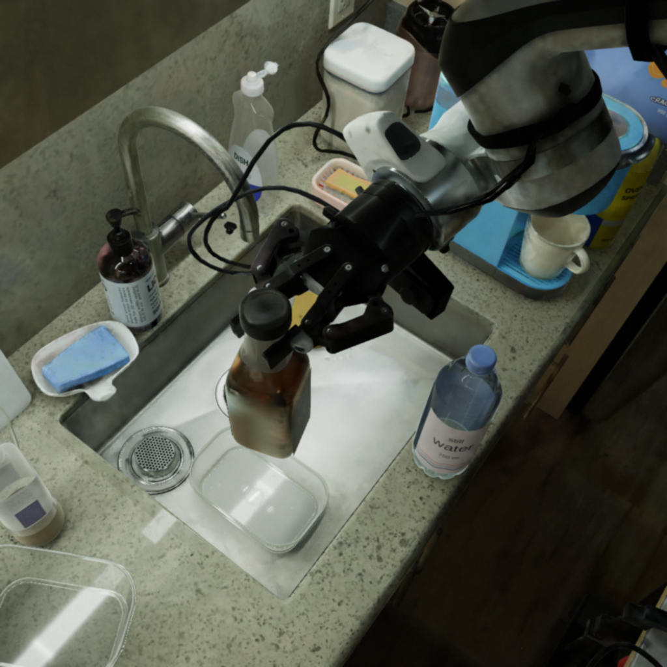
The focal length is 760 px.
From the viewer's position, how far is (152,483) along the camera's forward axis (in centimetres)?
114.3

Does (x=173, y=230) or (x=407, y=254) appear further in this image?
(x=173, y=230)

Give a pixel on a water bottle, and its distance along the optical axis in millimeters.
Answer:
(468, 397), 847 millimeters

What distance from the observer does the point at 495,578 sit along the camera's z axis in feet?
5.894

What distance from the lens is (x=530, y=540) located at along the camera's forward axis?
1.853 meters

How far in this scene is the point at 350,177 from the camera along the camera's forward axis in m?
1.264

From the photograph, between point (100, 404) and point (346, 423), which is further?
point (346, 423)

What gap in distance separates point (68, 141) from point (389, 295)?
57.7 cm

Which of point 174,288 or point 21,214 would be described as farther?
point 174,288

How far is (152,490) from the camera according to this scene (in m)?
1.138

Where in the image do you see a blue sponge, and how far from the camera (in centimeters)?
[91,352], 104.6 centimeters

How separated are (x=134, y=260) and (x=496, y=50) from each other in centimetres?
60.9

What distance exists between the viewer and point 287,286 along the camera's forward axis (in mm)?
631

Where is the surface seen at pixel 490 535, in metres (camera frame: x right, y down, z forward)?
(0.381, 0.492, 1.853)

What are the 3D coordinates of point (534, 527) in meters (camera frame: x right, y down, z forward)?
(0.494, 0.478, 1.873)

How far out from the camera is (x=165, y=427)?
1.197 metres

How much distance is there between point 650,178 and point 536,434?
0.858 metres

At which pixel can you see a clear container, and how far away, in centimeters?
[275, 496], 114.7 centimeters

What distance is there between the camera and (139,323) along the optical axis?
3.565ft

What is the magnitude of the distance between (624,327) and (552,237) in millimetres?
619
